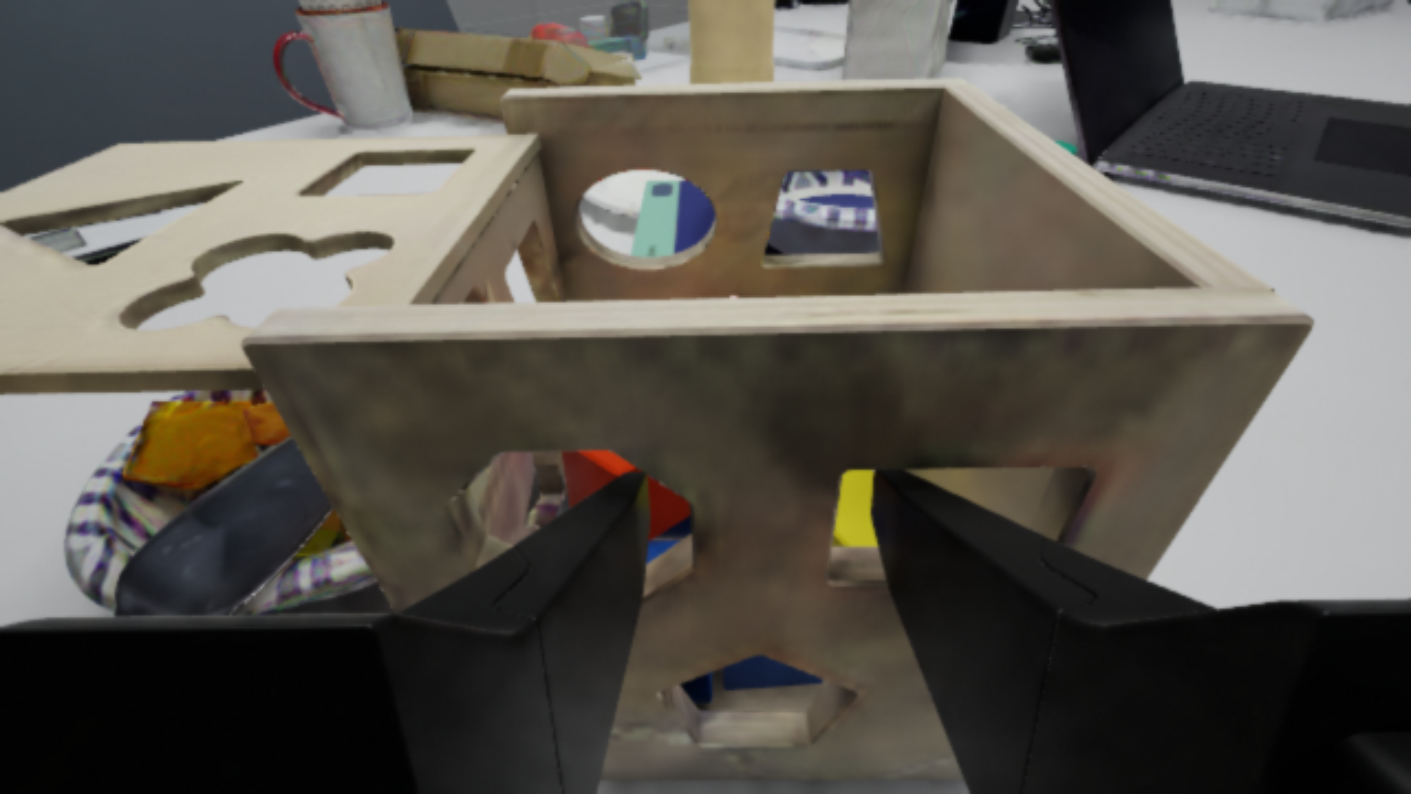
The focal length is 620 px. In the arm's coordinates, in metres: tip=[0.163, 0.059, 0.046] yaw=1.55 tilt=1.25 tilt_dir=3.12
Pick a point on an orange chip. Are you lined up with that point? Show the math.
Orange chip: pixel (197, 457)
Spot straight below the gripper: (749, 736)
Error right in the image ≈ -0.199 m
Error up in the image ≈ 0.088 m
Image right, in the arm's axes = (cos(yaw), sin(yaw)) = (cos(1.55), sin(1.55)) = (0.021, 1.000)
Image up, in the arm's axes = (-sin(yaw), cos(yaw)) = (-1.000, 0.021)
Move = error right × image right + error up × image up = -0.199 × (0.021, 1.000) + 0.088 × (-1.000, 0.021) = (-0.092, -0.197) m
Target = tip + move = (0.163, 0.059) + (-0.092, -0.197) = (0.071, -0.138) m
Distance to move = √((-0.092)² + (-0.197)²) = 0.217 m
Lined up (within 0.02 m)? 0.217 ≥ 0.02, so no
